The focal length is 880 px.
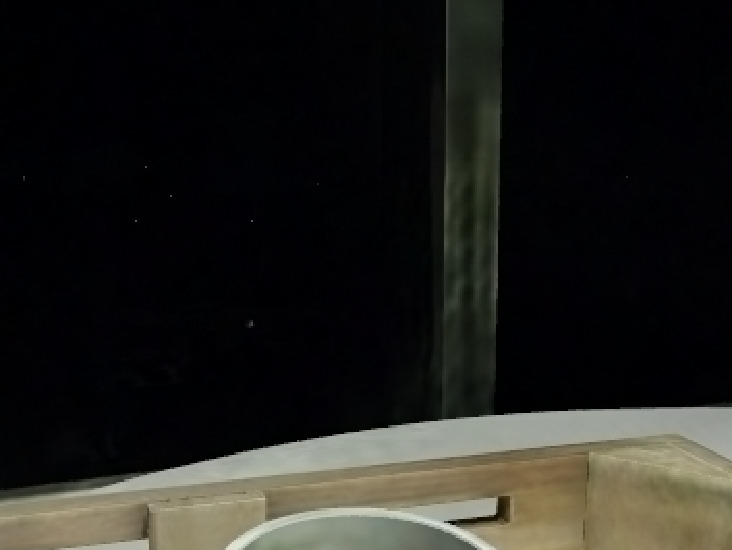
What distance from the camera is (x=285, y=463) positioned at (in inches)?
15.13

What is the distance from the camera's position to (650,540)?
0.261 m

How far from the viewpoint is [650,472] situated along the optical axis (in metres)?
0.258

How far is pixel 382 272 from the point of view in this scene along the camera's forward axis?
905 millimetres

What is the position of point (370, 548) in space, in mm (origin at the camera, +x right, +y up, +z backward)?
(0, -36, -115)

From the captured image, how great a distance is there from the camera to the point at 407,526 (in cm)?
11.3

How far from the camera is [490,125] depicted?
2.451ft

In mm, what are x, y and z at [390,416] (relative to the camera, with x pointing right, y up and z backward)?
(23, -146, -906)

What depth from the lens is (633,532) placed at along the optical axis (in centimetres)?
26.3

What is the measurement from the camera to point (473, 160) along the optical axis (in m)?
0.747

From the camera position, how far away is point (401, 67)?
2.698 feet
